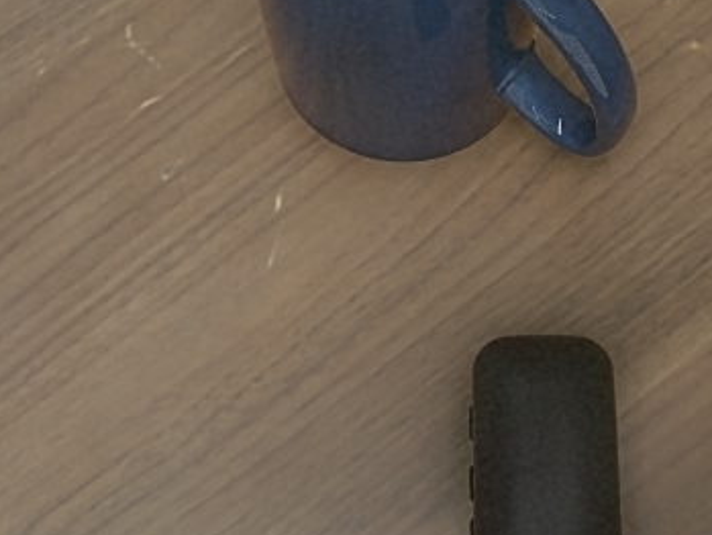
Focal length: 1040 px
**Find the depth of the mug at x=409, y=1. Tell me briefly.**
24.6 centimetres.

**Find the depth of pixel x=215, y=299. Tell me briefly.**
32.1 centimetres.

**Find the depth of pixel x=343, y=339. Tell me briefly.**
31.4 centimetres.

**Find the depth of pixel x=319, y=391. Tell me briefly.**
31.1 centimetres.

